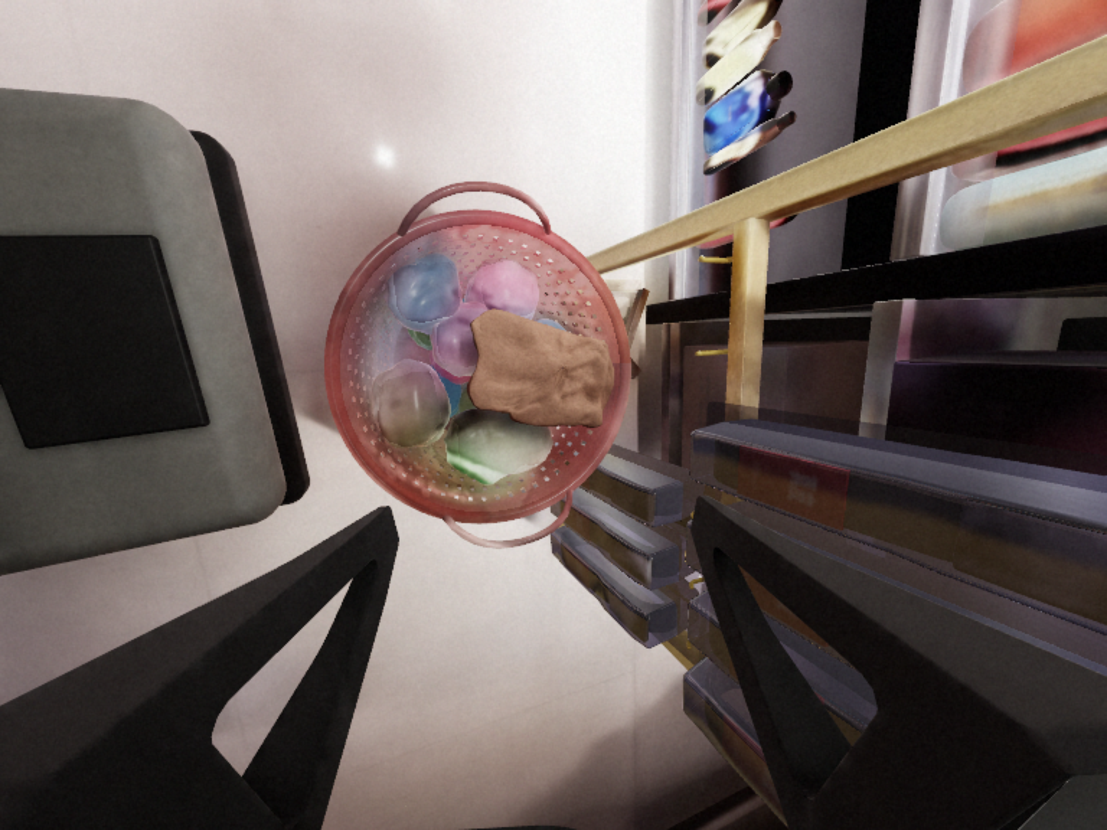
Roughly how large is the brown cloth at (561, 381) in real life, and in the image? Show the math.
Real size ≈ 16.6 cm
Opposite edges: (478, 356), (609, 396)
Size in pixels = sqrt((609 - 478)^2 + (396 - 356)^2) = 137 px
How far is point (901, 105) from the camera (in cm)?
70.1
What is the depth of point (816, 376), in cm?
55.1
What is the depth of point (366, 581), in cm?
9.9
